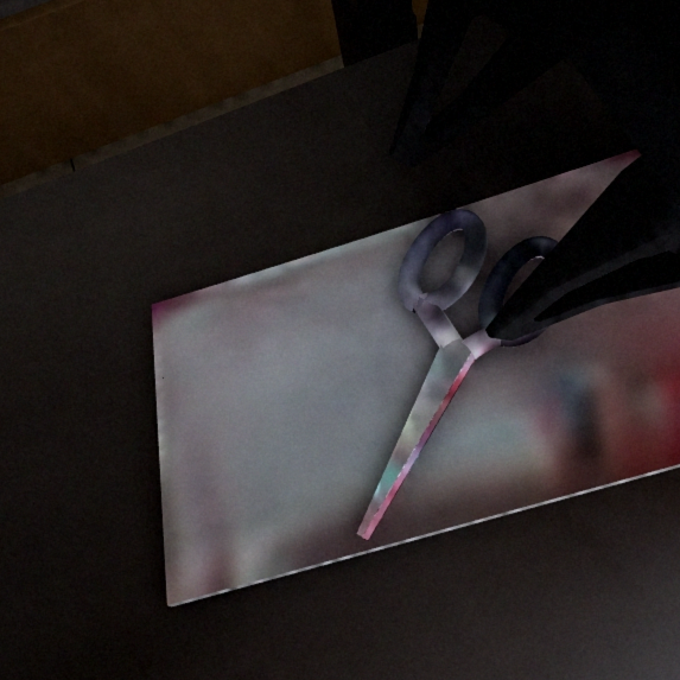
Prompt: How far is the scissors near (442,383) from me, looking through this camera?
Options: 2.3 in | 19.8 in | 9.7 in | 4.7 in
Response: 9.7 in

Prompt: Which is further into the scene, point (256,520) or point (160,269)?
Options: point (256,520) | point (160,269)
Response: point (160,269)

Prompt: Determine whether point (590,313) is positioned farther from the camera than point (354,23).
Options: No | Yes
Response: No

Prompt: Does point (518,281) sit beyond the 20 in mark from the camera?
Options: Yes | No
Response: No

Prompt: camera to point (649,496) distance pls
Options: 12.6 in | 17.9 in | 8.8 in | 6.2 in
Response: 8.8 in

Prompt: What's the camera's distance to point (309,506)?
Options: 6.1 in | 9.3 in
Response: 9.3 in

